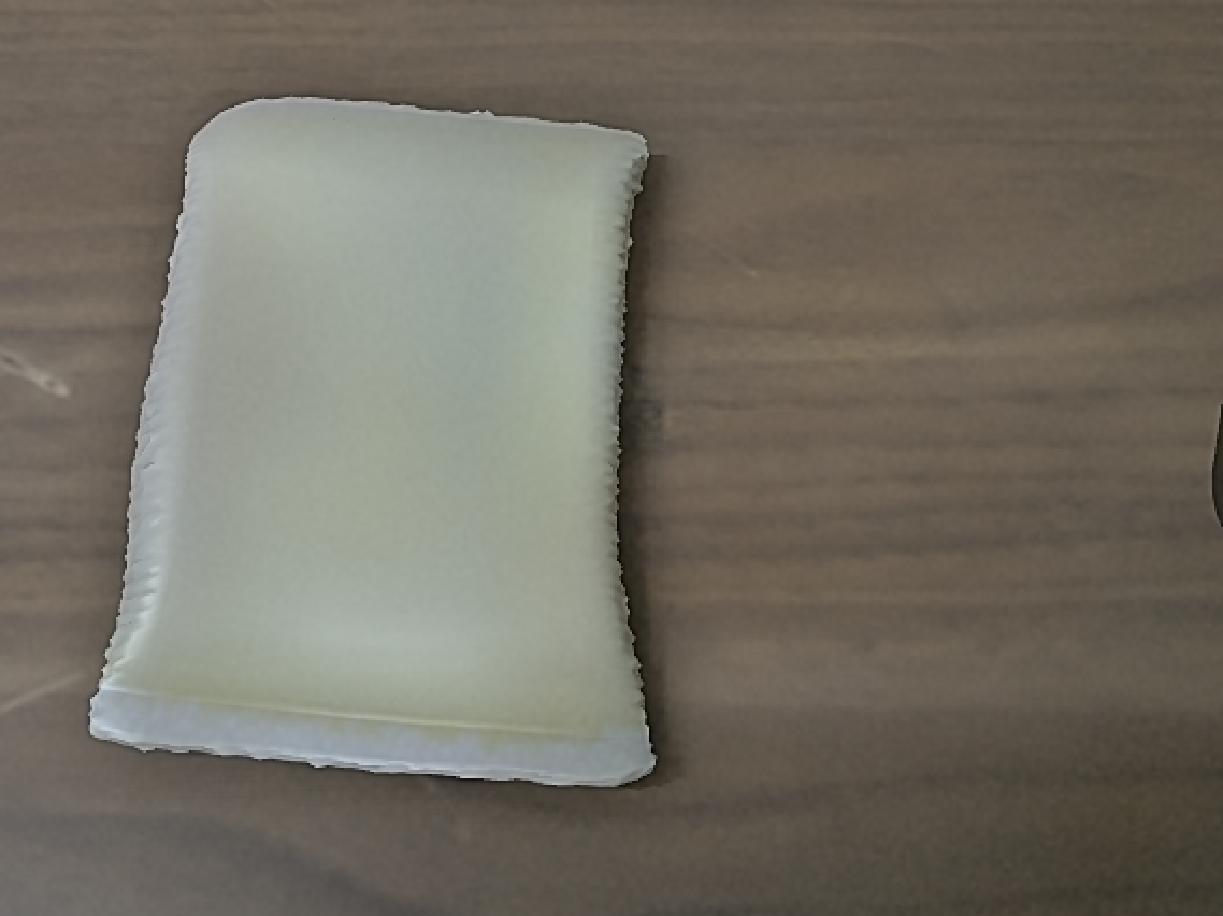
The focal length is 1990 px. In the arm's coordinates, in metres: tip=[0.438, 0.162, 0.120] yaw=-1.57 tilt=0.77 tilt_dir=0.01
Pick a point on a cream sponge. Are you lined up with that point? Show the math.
Cream sponge: pixel (314, 411)
Going straight down, the gripper lands at: (445, 877)
Error right in the image ≈ -0.019 m
Error up in the image ≈ 0.066 m
Image right, in the arm's axes = (cos(yaw), sin(yaw)) = (cos(-1.57), sin(-1.57)) = (0.001, -1.000)
Image up, in the arm's axes = (-sin(yaw), cos(yaw)) = (1.000, 0.001)
Move = error right · image right + error up · image up = -0.019 · (0.001, -1.000) + 0.066 · (1.000, 0.001) = (0.066, 0.019) m
Target = tip + move = (0.438, 0.162) + (0.066, 0.019) = (0.504, 0.181) m
Distance to move = √(0.066² + 0.019²) = 0.069 m
Lined up (within 0.02 m)? 0.069 ≥ 0.02, so no
